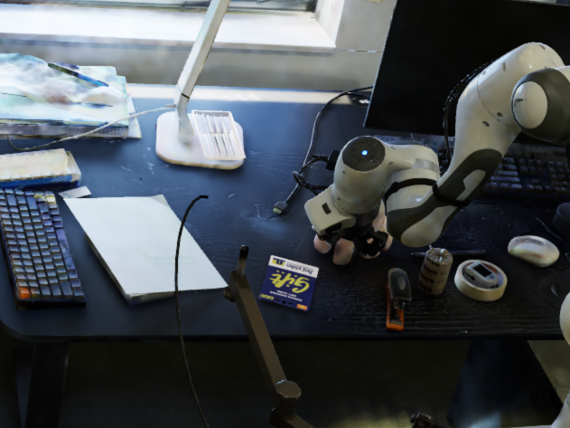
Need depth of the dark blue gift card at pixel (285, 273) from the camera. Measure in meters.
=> 2.77 m
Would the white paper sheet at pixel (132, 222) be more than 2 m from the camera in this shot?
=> yes
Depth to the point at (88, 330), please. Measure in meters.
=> 2.55 m
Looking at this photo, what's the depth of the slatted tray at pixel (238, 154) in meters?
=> 3.04 m
